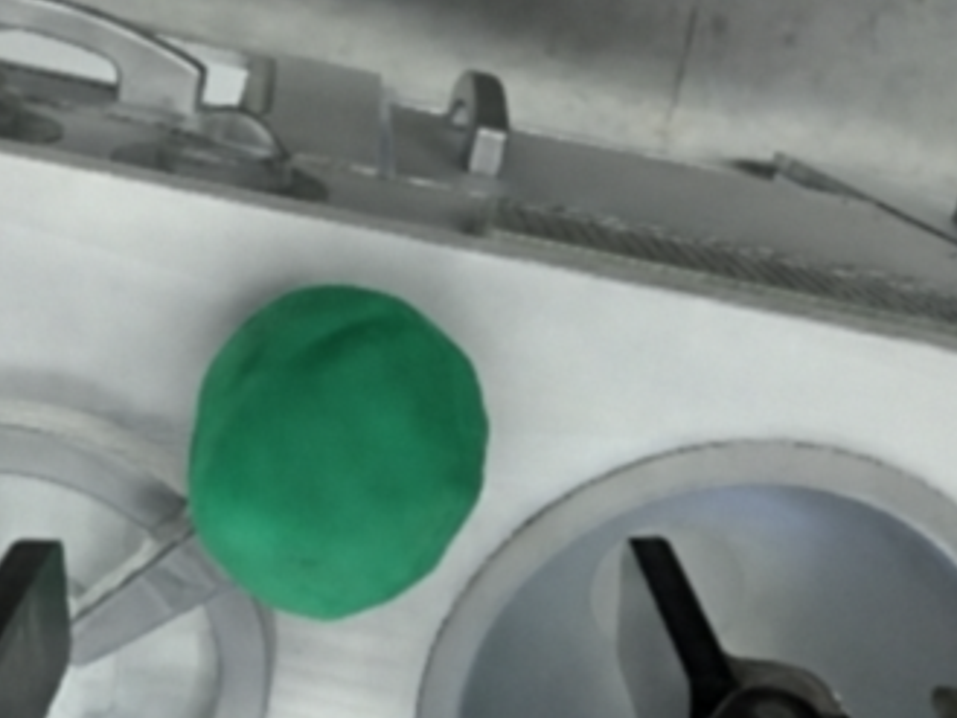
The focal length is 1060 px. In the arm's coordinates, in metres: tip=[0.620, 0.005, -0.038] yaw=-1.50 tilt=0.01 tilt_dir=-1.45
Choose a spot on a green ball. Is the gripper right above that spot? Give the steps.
Green ball: at (362, 440)
Spot straight below the gripper: (345, 496)
Offset right in the image ≈ 0.003 m
Offset up in the image ≈ 0.010 m
Image right, in the arm's axes = (cos(yaw), sin(yaw)) = (cos(-1.50), sin(-1.50)) = (0.071, -0.997)
Image up, in the arm's axes = (-sin(yaw), cos(yaw)) = (0.997, 0.071)
Move = offset right × image right + offset up × image up = 0.003 × (0.071, -0.997) + 0.010 × (0.997, 0.071) = (0.010, -0.002) m
New position = tip + move = (0.620, 0.005) + (0.010, -0.002) = (0.630, 0.003) m
Length of the move = √(0.010² + (-0.002)²) = 0.010 m
Lined up (within 0.02 m)? 0.010 < 0.02, so yes
